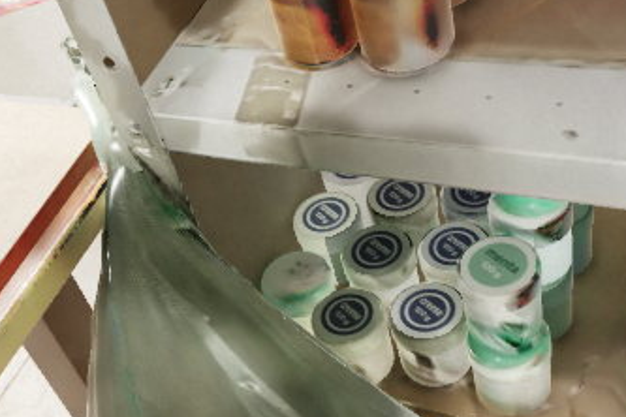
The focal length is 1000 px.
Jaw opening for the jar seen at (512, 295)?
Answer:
5.3 cm
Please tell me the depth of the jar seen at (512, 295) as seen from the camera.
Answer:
65.0 cm
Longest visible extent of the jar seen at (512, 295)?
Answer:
7.9 cm
